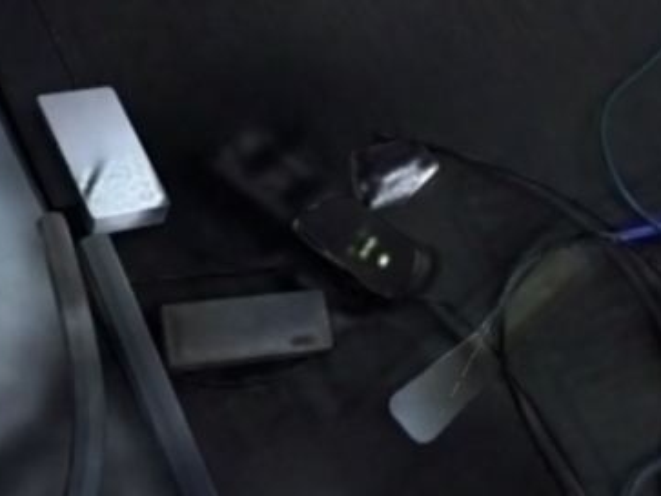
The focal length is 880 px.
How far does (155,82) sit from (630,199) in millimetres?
560

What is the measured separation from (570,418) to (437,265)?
214 millimetres

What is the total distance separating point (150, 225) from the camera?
0.908 m

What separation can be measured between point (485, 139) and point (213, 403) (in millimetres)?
452

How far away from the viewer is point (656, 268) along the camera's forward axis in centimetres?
103.3

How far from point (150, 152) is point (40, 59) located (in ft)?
0.488

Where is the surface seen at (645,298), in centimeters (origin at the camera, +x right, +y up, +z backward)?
(35.6, -5.7, -105.5)

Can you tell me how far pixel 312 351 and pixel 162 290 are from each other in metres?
0.163

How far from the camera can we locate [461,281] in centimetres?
99.3

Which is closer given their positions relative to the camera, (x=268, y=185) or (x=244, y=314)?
(x=244, y=314)

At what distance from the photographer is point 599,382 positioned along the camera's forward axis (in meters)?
1.003

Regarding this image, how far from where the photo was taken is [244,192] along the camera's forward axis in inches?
37.45

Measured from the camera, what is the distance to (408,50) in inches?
42.26

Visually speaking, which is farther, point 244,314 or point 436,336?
point 436,336

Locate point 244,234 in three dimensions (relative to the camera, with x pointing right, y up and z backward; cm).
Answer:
(-9.2, 1.5, -93.6)

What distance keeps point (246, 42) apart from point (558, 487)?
0.589 metres

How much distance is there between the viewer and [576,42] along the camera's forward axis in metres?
1.150

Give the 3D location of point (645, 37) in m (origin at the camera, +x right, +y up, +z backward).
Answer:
(0.400, 0.270, -1.185)

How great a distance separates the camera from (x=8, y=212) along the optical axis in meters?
0.156

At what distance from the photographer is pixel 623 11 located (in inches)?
46.82
